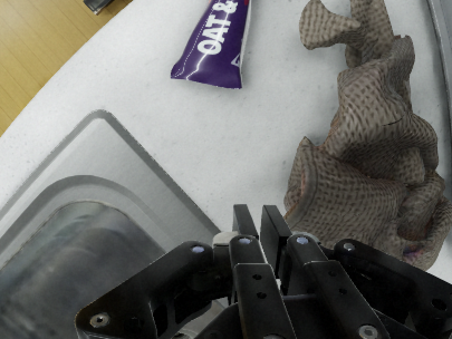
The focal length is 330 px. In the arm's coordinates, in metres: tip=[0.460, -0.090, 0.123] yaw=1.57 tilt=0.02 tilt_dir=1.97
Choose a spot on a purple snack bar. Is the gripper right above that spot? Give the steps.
Purple snack bar: at (219, 27)
Spot straight below the gripper: (232, 175)
Gap right in the picture ≈ -0.014 m
Gap up in the picture ≈ 0.107 m
Picture right, in the arm's axes = (cos(yaw), sin(yaw)) = (cos(1.57), sin(1.57)) = (0.001, 1.000)
Picture up, in the arm's axes = (-sin(yaw), cos(yaw)) = (-1.000, 0.001)
Move = gap right * picture right + gap up * picture up = -0.014 * (0.001, 1.000) + 0.107 * (-1.000, 0.001) = (-0.107, -0.014) m
Goal = tip + move = (0.460, -0.090) + (-0.107, -0.014) = (0.353, -0.104) m
Length of the move = sqrt((-0.107)^2 + (-0.014)^2) = 0.108 m
Lined up (within 0.02 m)? 0.108 >= 0.02, so no
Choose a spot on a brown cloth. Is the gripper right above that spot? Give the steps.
Brown cloth: at (371, 177)
Spot straight below the gripper: (232, 175)
Gap right in the picture ≈ 0.094 m
Gap up in the picture ≈ 0.013 m
Picture right, in the arm's axes = (cos(yaw), sin(yaw)) = (cos(1.57), sin(1.57)) = (0.001, 1.000)
Picture up, in the arm's axes = (-sin(yaw), cos(yaw)) = (-1.000, 0.001)
Move = gap right * picture right + gap up * picture up = 0.094 * (0.001, 1.000) + 0.013 * (-1.000, 0.001) = (-0.013, 0.094) m
Goal = tip + move = (0.460, -0.090) + (-0.013, 0.094) = (0.447, 0.004) m
Length of the move = sqrt((-0.013)^2 + 0.094^2) = 0.095 m
Lined up (within 0.02 m)? 0.095 >= 0.02, so no
